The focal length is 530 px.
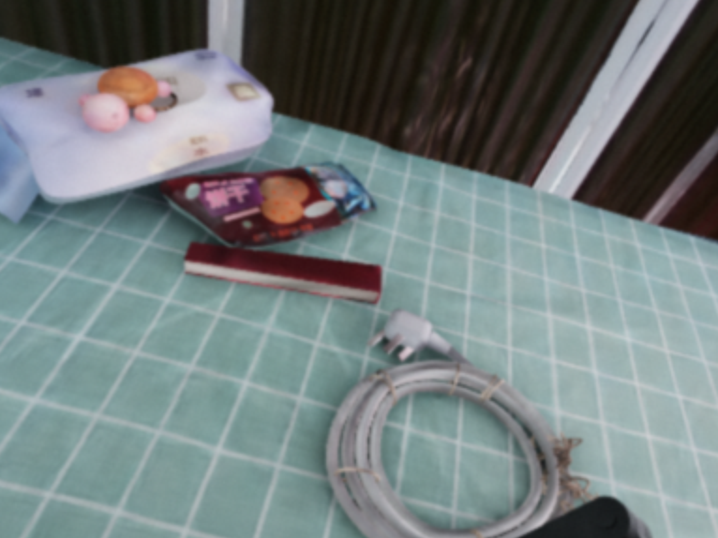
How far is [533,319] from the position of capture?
1.547 feet

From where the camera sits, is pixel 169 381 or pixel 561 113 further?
pixel 561 113

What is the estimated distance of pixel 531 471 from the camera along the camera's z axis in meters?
0.369

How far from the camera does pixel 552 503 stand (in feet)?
1.126

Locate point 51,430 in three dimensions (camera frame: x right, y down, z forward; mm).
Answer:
(-183, 96, 336)

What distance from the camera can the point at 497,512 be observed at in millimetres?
352

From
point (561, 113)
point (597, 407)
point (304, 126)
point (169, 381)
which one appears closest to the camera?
point (169, 381)

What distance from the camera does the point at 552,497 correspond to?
13.59 inches

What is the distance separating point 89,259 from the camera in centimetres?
42.3

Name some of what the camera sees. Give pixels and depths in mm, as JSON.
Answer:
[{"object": "light purple tissue pack", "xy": [19, 165], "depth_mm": 422}, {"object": "dark red box", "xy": [355, 274], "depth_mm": 442}, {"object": "snack packet", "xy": [244, 205], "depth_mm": 456}]

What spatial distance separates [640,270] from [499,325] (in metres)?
0.204

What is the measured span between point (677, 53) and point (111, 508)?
86.2cm

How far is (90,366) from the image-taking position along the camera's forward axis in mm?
367

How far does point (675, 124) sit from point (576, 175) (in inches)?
8.24

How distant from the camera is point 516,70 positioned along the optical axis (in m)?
0.796

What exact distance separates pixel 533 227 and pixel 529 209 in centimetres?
3.1

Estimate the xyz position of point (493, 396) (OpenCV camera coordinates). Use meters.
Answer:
(0.102, 0.094, 0.392)

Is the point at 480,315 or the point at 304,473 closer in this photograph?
the point at 304,473
